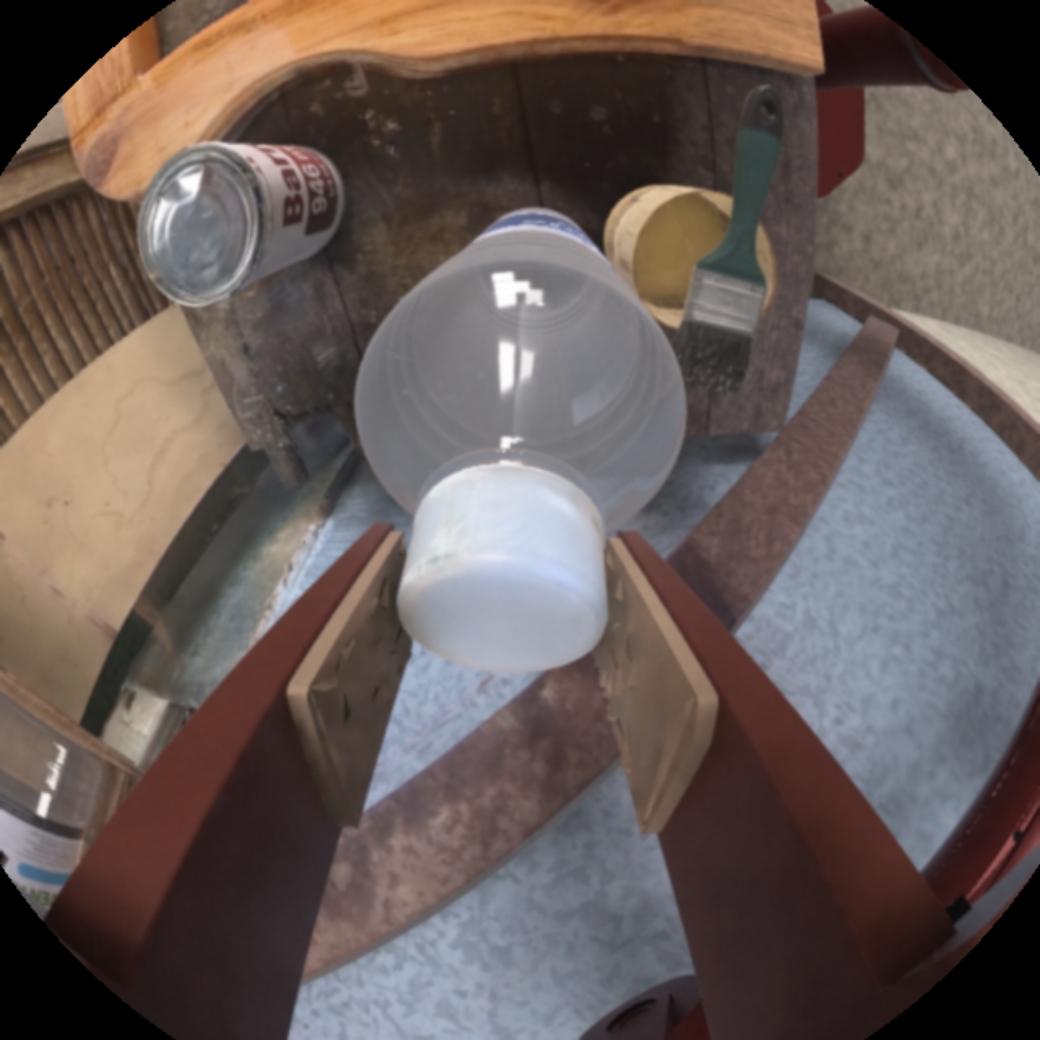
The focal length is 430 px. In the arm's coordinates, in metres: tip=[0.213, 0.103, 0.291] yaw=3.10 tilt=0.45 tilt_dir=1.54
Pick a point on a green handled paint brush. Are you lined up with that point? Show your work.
Green handled paint brush: at (715, 314)
Going straight down, the gripper lands at: (511, 266)
Error right in the image ≈ 0.120 m
Error up in the image ≈ -0.001 m
Image right, in the arm's axes = (cos(yaw), sin(yaw)) = (cos(3.10), sin(3.10)) = (-0.999, 0.042)
Image up, in the arm's axes = (-sin(yaw), cos(yaw)) = (-0.042, -0.999)
Move = error right × image right + error up × image up = 0.120 × (-0.999, 0.042) + (-0.001) × (-0.042, -0.999) = (-0.120, 0.006) m
Target = tip + move = (0.213, 0.103) + (-0.120, 0.006) = (0.093, 0.109) m
Length of the move = √((-0.120)² + 0.006²) = 0.120 m
Lined up (within 0.02 m)? 0.120 ≥ 0.02, so no
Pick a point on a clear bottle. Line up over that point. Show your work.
Clear bottle: at (556, 387)
Going straight down, the gripper lands at: (511, 266)
Error right in the image ≈ 0.007 m
Error up in the image ≈ 0.027 m, after correcting for the viewing angle (in raw pixels, the point is below the landing spot)
Image right, in the arm's axes = (cos(yaw), sin(yaw)) = (cos(3.10), sin(3.10)) = (-0.999, 0.042)
Image up, in the arm's axes = (-sin(yaw), cos(yaw)) = (-0.042, -0.999)
Move = error right × image right + error up × image up = 0.007 × (-0.999, 0.042) + 0.027 × (-0.042, -0.999) = (-0.008, -0.027) m
Target = tip + move = (0.213, 0.103) + (-0.008, -0.027) = (0.205, 0.076) m
Length of the move = √((-0.008)² + (-0.027)²) = 0.028 m
Lined up before the move (within 0.02 m)? 0.028 ≥ 0.02, so no
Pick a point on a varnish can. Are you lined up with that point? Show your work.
Varnish can: at (293, 205)
Going straight down, the gripper lands at: (511, 266)
Error right in the image ≈ -0.140 m
Error up in the image ≈ 0.057 m
Image right, in the arm's axes = (cos(yaw), sin(yaw)) = (cos(3.10), sin(3.10)) = (-0.999, 0.042)
Image up, in the arm's axes = (-sin(yaw), cos(yaw)) = (-0.042, -0.999)
Move = error right × image right + error up × image up = -0.140 × (-0.999, 0.042) + 0.057 × (-0.042, -0.999) = (0.137, -0.063) m
Target = tip + move = (0.213, 0.103) + (0.137, -0.063) = (0.350, 0.040) m
Length of the move = √(0.137² + (-0.063)²) = 0.151 m
Lined up (within 0.02 m)? 0.151 ≥ 0.02, so no
